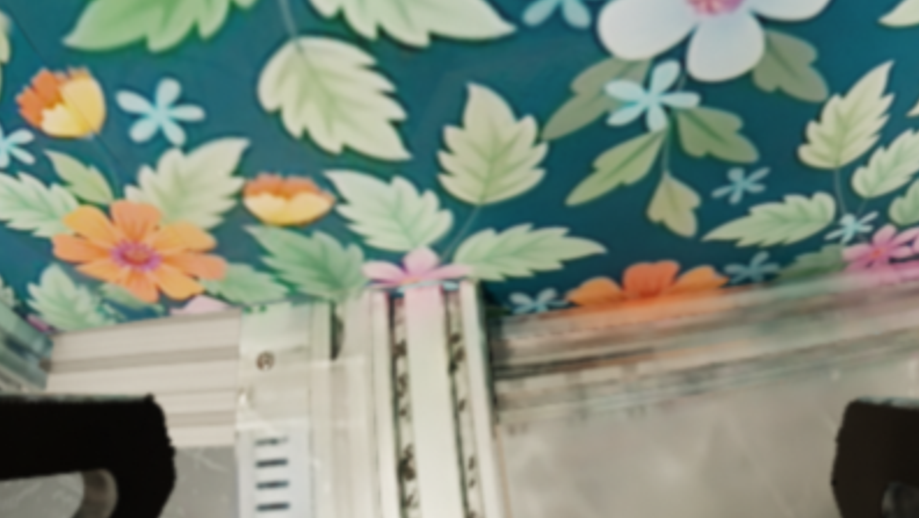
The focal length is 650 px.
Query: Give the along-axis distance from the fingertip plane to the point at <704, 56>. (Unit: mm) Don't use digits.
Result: One hundred sixty-nine millimetres
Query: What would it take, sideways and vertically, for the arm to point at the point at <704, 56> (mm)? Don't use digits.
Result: Right by sixty-five millimetres / up by seventy-two millimetres
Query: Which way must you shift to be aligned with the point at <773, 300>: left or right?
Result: Right
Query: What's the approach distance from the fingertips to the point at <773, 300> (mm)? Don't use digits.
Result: Two hundred ninety millimetres
